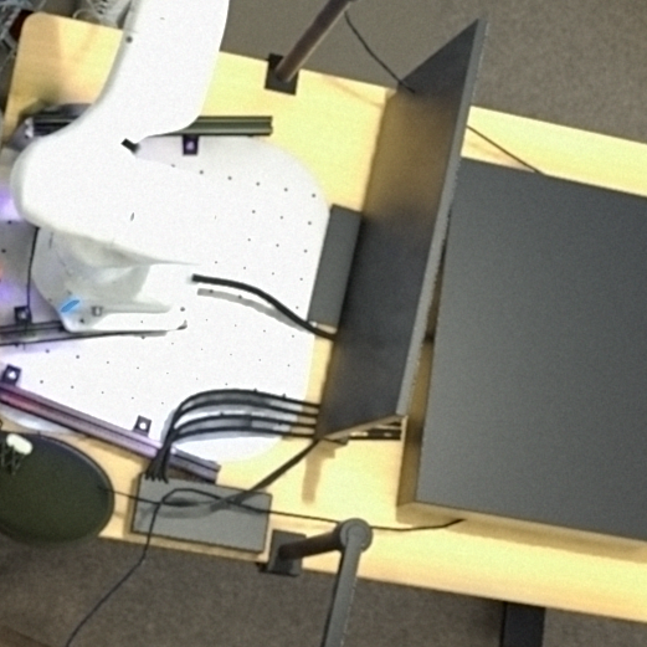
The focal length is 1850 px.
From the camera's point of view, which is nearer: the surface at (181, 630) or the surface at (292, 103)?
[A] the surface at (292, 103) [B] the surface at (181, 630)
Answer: [A] the surface at (292, 103)
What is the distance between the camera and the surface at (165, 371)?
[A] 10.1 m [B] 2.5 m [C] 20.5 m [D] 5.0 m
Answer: [B] 2.5 m
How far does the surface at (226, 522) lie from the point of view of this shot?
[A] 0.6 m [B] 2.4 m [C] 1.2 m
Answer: [B] 2.4 m
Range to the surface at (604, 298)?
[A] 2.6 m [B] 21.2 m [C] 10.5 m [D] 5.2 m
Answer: [A] 2.6 m
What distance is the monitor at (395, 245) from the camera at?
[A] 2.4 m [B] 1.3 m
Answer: [A] 2.4 m
